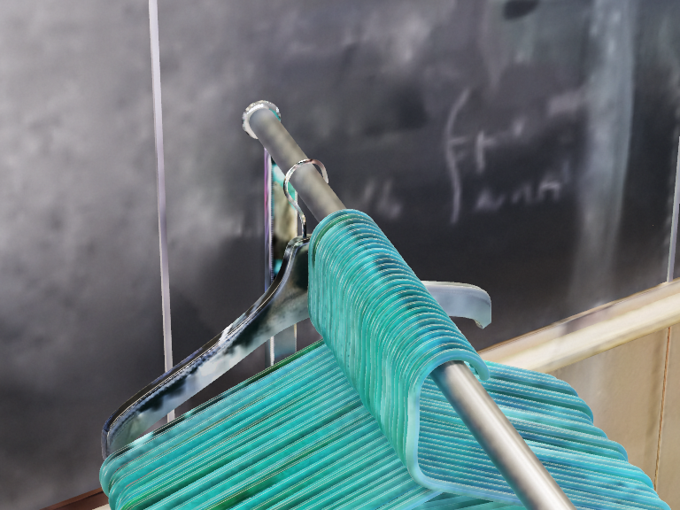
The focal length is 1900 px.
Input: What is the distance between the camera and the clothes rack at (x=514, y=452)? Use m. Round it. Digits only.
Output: 1.2
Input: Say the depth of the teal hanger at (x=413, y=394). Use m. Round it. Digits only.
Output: 1.3
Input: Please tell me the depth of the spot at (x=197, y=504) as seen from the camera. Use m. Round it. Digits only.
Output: 1.5
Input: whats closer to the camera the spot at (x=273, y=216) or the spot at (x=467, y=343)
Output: spot at (x=467, y=343)
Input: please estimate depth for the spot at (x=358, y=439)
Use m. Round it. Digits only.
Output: 1.5
